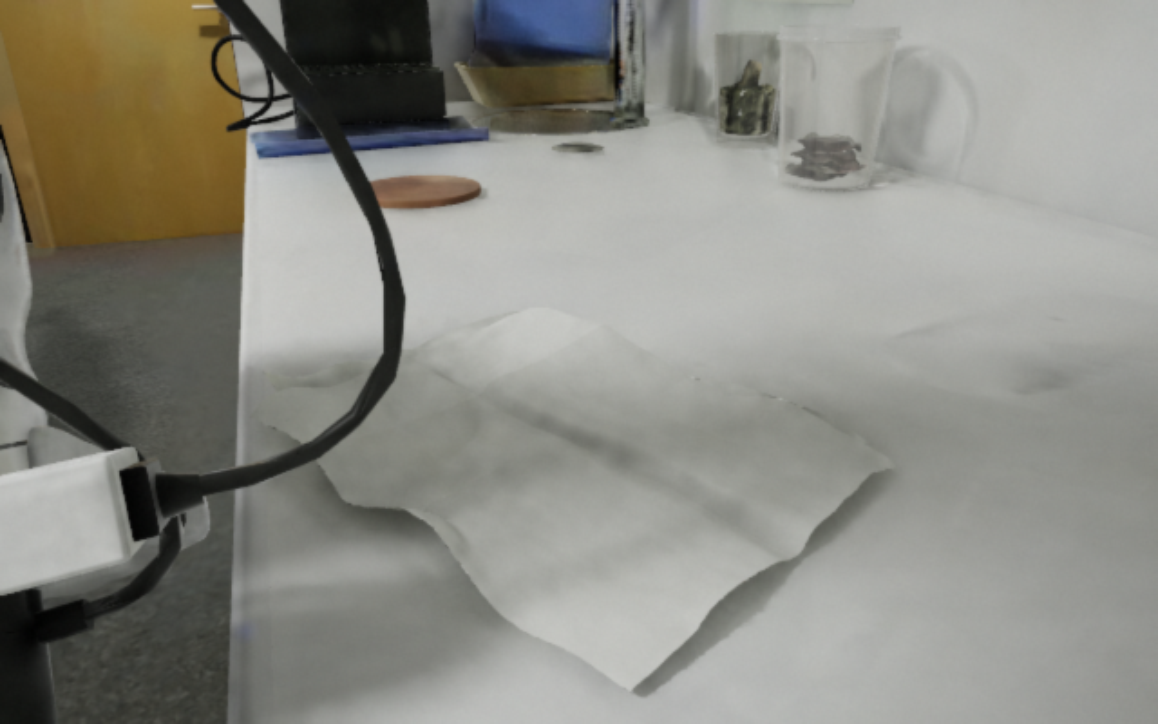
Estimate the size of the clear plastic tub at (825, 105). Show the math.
Actual size ≈ 13.3 cm
Edges: (839, 23), (839, 190)
Apparent size = 190 − 23 = 167 px
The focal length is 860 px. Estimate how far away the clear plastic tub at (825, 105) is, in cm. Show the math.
Distance = focal length × actual size ÷ apparent size = 860 × 13.3 ÷ 167 = 68.5 cm
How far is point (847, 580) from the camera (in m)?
0.25
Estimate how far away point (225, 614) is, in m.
1.59
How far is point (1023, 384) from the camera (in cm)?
37.5
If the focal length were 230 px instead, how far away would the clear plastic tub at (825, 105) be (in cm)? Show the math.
Distance = focal length × actual size ÷ apparent size = 230 × 13.3 ÷ 167 = 18.3 cm
